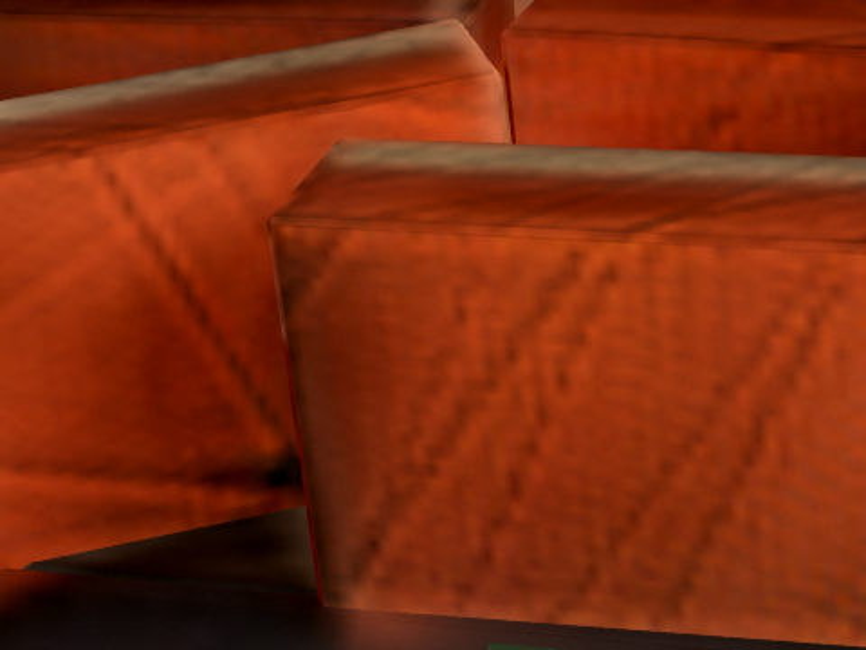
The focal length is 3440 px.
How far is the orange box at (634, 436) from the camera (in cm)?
57.3
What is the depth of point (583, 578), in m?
0.572
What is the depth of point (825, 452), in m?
0.548
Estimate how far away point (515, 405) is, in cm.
56.1
